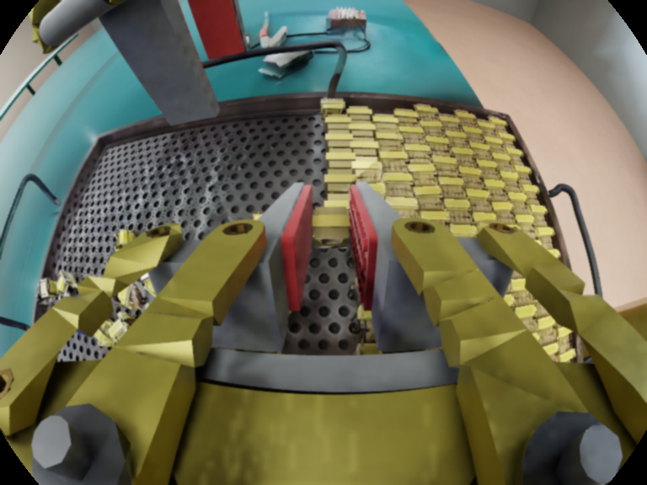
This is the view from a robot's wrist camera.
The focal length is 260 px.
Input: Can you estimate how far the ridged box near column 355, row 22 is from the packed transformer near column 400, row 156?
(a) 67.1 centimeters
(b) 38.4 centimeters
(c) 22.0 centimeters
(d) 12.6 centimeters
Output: c
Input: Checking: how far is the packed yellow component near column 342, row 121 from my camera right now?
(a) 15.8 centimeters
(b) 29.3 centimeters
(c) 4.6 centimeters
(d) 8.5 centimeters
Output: a
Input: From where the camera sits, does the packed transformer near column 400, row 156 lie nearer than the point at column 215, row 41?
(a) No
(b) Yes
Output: a
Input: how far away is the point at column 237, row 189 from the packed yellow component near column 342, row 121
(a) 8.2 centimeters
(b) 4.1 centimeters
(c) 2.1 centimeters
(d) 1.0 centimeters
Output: a
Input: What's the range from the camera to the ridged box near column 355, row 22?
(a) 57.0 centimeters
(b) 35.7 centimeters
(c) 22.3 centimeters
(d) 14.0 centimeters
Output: c
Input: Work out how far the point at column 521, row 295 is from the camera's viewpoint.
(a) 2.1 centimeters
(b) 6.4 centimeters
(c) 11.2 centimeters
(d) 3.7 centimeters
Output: c
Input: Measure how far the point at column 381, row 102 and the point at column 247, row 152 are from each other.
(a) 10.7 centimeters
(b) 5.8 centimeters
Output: a
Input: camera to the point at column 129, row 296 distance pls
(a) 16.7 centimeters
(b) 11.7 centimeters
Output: b
